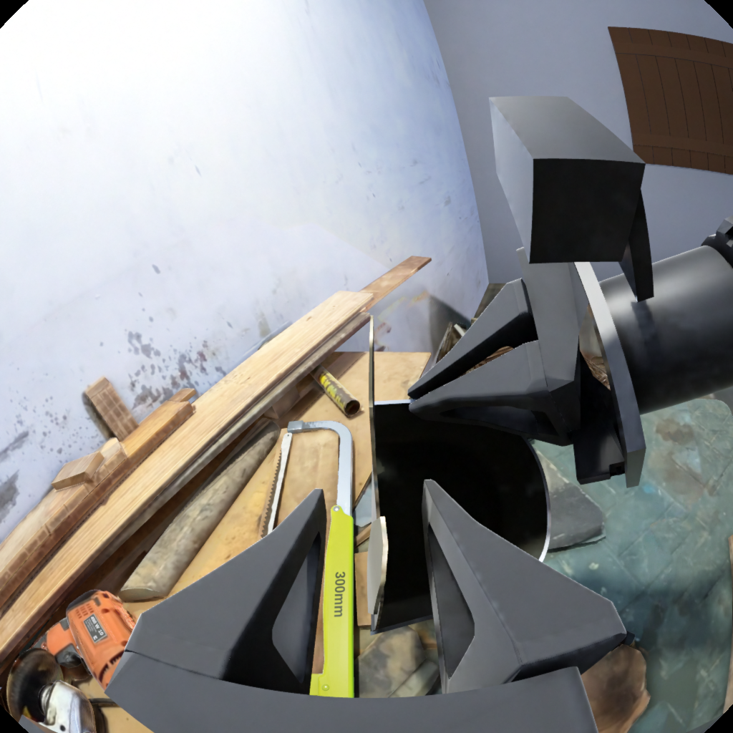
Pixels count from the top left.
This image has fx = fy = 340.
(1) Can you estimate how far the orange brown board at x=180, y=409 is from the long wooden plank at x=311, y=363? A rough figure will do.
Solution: 21 cm
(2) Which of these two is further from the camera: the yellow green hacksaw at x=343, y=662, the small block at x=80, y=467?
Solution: The small block
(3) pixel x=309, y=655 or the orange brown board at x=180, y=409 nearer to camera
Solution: Pixel x=309, y=655
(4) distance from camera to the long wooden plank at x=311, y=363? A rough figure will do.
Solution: 53 cm
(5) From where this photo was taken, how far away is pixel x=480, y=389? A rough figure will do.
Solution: 13 cm
